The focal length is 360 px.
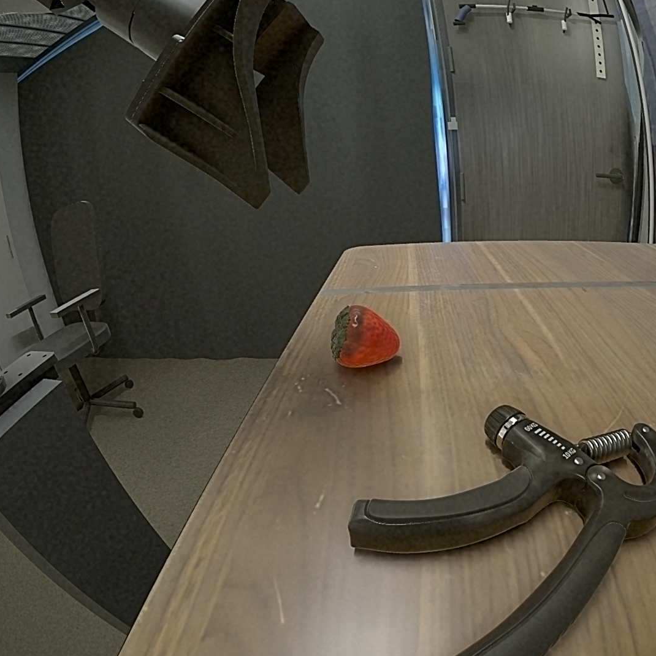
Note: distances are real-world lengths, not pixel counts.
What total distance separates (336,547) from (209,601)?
0.191ft

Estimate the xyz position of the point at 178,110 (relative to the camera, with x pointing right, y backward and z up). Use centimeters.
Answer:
(-7.8, -14.9, 11.0)

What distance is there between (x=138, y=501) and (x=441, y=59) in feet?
7.50

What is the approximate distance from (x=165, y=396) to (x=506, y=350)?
6.340 feet

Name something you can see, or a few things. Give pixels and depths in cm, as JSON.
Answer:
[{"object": "strawberry", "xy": [364, 329], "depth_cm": 23.1}, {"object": "black hand grip trainer", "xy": [552, 610], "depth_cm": 6.8}]

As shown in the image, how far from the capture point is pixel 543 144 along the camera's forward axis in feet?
4.40

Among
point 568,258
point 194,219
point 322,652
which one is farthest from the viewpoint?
point 194,219

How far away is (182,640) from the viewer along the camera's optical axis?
9.2cm

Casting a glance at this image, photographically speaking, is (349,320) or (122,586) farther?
(122,586)

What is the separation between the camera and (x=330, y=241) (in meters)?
1.72

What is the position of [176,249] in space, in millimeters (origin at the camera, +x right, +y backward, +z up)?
(-858, -1877, 434)

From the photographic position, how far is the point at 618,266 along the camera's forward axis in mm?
371

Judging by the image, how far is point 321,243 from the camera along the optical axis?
173.5 centimetres

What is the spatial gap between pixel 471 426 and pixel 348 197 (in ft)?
5.07

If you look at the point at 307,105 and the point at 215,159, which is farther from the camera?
the point at 307,105

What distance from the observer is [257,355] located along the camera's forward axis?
2.10m

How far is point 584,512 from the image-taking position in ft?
0.36

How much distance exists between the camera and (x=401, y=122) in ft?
4.69
